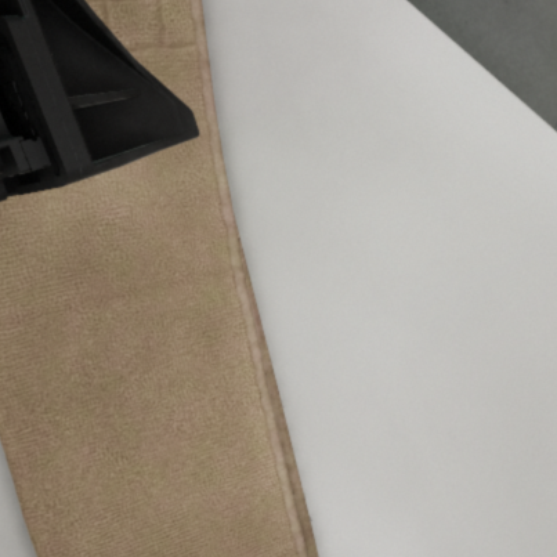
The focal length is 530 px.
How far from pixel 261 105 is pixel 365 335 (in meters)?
0.17

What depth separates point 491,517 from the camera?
423mm

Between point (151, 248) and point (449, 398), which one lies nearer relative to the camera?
point (151, 248)

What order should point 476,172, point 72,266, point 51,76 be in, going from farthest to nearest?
1. point 476,172
2. point 72,266
3. point 51,76

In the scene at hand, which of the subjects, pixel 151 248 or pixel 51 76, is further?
pixel 151 248

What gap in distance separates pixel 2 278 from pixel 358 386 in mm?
237

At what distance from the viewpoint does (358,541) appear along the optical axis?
0.40 m

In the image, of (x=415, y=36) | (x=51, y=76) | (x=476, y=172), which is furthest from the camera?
(x=476, y=172)

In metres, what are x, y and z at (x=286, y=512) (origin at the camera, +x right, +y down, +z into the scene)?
(0.006, 0.157, 0.369)

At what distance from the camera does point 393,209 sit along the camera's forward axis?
369 mm

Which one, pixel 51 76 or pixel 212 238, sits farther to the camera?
pixel 212 238

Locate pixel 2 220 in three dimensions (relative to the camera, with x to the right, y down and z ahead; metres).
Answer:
(-0.154, -0.033, 0.305)

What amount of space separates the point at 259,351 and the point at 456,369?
155mm

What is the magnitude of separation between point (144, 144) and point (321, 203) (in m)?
0.17

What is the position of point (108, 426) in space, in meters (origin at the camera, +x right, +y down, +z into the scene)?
(-0.102, 0.089, 0.334)

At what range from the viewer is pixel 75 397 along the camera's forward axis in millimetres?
327

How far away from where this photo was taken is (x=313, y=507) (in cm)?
38.4

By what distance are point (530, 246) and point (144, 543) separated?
1.116 feet

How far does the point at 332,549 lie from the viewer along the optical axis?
1.287ft

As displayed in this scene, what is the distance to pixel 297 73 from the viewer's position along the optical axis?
34.1cm

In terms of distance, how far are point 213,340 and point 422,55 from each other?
0.24 m

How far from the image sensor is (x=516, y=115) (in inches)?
15.09

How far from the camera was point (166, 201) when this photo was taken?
32.3cm
